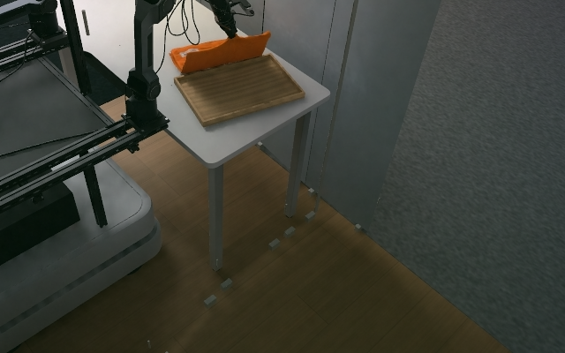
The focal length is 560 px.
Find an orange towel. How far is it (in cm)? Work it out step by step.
Position in the image: (240, 50)
Opposite edges: (173, 62), (268, 40)
Apparent size = sqrt((268 - 173)^2 + (62 - 40)^2) = 98 px
Real size ≈ 38.6 cm
Depth = focal length * real size / apparent size = 560 * 38.6 / 98 = 220.6 cm
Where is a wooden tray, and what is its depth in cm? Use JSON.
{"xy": [290, 78], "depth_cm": 213.6}
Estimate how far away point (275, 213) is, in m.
2.676
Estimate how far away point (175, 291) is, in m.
2.344
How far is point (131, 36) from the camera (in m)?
2.271
